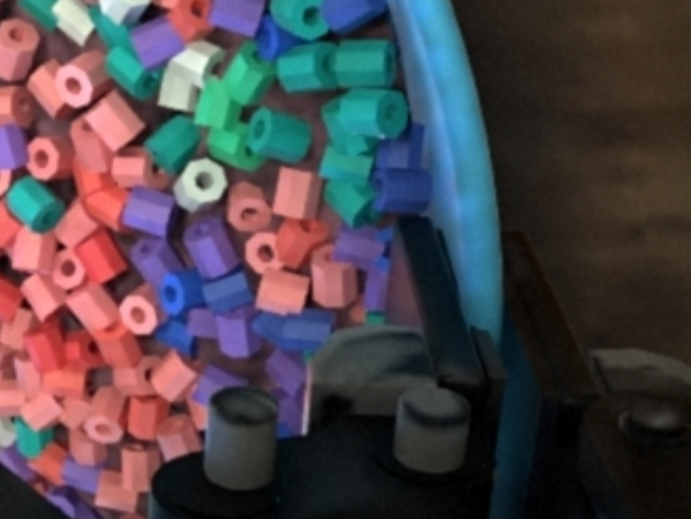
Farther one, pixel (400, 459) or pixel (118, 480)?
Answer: pixel (118, 480)
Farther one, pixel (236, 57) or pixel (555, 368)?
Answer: pixel (236, 57)
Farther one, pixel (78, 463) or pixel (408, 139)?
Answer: pixel (78, 463)
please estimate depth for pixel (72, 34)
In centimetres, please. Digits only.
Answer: 18.6
